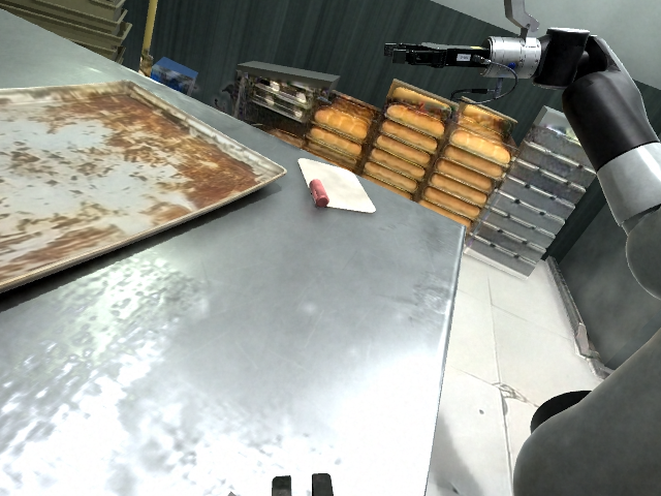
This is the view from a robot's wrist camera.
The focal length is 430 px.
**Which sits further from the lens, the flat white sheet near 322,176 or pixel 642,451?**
flat white sheet near 322,176

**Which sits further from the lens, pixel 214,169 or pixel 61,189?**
pixel 214,169

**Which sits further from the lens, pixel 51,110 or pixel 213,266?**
pixel 51,110

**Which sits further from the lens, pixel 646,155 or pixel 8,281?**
pixel 646,155

